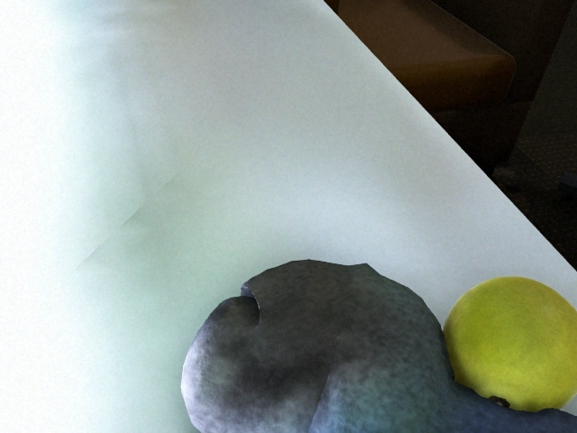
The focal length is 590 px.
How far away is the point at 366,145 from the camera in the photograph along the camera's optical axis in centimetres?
48.7

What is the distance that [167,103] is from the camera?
0.514 metres

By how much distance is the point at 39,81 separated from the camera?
525 millimetres

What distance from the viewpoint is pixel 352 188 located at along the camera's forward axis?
1.446 ft

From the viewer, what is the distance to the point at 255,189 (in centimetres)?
43.1

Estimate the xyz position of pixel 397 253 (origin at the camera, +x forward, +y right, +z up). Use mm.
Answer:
(390, 72, -25)

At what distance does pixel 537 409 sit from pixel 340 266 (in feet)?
0.383

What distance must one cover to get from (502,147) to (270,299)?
60.94 inches

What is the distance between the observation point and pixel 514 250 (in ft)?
1.320

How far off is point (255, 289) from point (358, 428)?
0.286ft

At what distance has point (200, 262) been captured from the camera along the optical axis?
370mm

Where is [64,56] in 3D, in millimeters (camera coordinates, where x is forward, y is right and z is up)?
(565, -215, 153)

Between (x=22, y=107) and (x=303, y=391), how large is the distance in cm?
36.6

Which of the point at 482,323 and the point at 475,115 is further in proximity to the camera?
the point at 475,115

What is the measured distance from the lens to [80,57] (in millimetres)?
566

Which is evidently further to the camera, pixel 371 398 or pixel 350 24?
pixel 350 24

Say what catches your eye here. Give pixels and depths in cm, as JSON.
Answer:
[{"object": "yellow lemon", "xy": [509, 319], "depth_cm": 26.8}]
